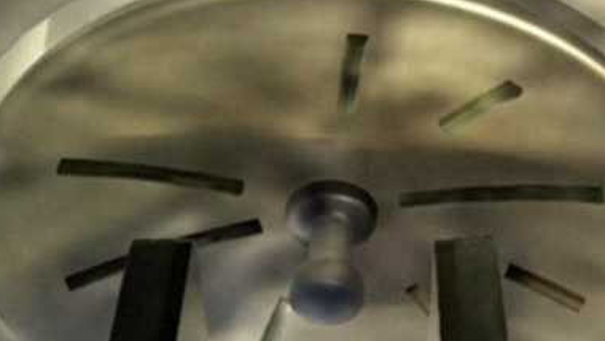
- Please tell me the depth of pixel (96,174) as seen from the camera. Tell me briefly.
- Close to 13.3 cm.
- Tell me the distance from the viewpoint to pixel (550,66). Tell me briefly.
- 11.6 cm.
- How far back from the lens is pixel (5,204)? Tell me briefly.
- Approximately 13.4 cm.
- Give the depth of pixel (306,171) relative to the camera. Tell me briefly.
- 14.0 cm or so.
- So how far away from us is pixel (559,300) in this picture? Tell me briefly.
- It's 14.7 cm away.
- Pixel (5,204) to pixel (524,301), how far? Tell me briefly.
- Looks like 6.4 cm.
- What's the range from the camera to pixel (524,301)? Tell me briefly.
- Its depth is about 15.1 cm.
